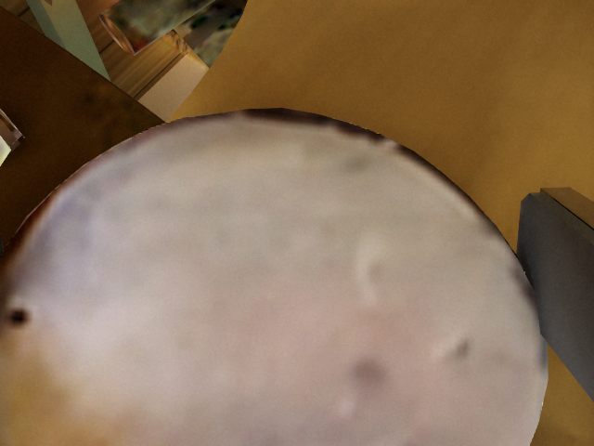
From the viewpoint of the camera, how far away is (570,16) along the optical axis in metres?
0.146

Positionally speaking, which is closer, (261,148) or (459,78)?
(261,148)

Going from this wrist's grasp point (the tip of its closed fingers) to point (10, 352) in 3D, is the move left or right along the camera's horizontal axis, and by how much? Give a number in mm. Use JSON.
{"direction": "left", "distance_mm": 31}

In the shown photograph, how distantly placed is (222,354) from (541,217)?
0.044 m

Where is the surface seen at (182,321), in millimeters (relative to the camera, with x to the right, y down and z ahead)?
(-14, 12, 71)

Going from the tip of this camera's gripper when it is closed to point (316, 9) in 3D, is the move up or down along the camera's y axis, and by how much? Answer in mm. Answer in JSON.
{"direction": "up", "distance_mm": 57}

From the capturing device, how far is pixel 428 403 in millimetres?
71

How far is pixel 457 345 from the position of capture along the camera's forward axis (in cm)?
7.3

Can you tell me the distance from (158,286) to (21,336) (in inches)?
0.69

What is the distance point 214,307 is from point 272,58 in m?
0.082

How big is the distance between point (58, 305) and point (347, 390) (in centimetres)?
3.8

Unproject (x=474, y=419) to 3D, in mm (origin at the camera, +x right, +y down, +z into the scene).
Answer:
(22, 24, 71)

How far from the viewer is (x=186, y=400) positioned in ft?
0.228

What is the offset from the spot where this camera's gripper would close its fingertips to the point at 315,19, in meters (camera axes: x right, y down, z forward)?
(0.009, -0.054, 0.063)

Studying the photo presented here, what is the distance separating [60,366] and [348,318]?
1.41 inches

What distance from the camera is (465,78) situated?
0.137 m

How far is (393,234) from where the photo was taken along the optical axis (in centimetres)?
7.5

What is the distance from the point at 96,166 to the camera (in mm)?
74

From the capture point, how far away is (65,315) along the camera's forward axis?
0.071 m

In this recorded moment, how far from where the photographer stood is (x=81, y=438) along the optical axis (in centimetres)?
6.8

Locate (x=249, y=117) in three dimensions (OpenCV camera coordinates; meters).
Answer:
(-0.006, -0.014, 0.076)

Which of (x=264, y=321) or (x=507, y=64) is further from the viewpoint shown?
(x=507, y=64)

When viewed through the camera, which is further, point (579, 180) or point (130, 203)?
point (579, 180)

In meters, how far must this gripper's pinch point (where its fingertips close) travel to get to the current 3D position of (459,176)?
0.067

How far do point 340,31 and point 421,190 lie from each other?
0.077 metres
